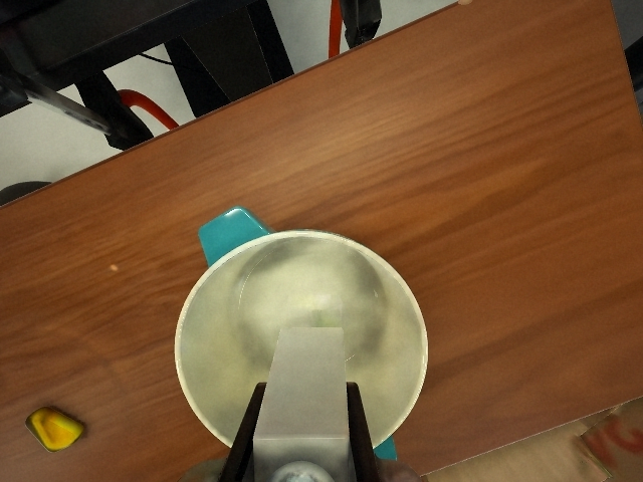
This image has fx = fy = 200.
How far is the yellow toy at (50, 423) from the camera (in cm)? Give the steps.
True size: about 4.0 cm
Endpoints: (36, 409), (71, 444)
Apparent size = sqrt((71 - 36)^2 + (444 - 409)^2) = 49 px
Depth = focal length * true size / apparent size = 200 * 4.0 / 49 = 16.3 cm
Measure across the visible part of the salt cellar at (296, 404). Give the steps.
True size: about 2.9 cm
Endpoints: (261, 404), (347, 404)
Apparent size = 347 - 261 = 86 px
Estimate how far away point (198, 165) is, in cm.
14.9
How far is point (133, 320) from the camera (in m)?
0.161
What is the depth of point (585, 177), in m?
0.150
